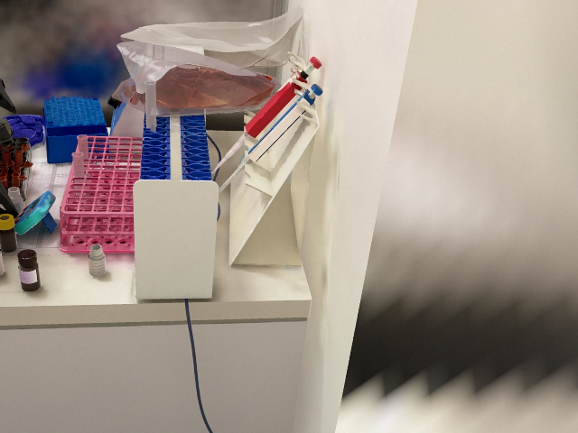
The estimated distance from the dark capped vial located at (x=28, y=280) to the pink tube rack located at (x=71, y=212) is 4.4 inches.
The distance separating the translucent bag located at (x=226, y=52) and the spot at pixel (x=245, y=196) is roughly 8.7 inches.
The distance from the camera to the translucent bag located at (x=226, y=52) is 40.3 inches.
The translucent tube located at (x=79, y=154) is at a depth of 39.4 inches.
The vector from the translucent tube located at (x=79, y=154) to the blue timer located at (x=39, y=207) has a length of 4.0 inches.
